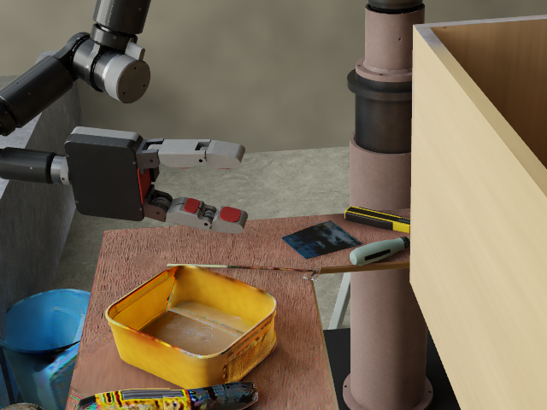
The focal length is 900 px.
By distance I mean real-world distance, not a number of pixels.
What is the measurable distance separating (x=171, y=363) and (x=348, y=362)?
0.958 meters

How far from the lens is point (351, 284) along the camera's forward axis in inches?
70.04

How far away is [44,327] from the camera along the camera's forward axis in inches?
94.48

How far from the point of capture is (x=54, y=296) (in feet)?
7.826

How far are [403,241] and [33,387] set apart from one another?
119.6 cm

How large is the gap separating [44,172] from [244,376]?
0.471m

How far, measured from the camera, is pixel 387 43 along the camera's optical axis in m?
1.519

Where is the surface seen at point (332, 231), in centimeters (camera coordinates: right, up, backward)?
(9.8, -4.4, -148.2)

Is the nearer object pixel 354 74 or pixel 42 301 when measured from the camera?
pixel 354 74

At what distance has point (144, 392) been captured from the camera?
41.91 inches

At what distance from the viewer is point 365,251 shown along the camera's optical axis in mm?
1375

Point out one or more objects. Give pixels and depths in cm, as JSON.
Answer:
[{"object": "thin square sheet", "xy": [334, 234], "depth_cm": 147.4}, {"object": "yellow rectangular tub", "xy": [167, 333], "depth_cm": 122.3}]

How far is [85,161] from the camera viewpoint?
1.357 metres

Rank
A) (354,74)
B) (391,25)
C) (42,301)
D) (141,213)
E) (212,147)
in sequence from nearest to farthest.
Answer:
(212,147) → (141,213) → (391,25) → (354,74) → (42,301)

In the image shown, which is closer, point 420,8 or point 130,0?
point 130,0

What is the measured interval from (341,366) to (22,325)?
877 millimetres

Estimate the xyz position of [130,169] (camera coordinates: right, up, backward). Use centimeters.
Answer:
(-21.5, 5.3, -134.9)

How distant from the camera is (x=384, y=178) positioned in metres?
1.605
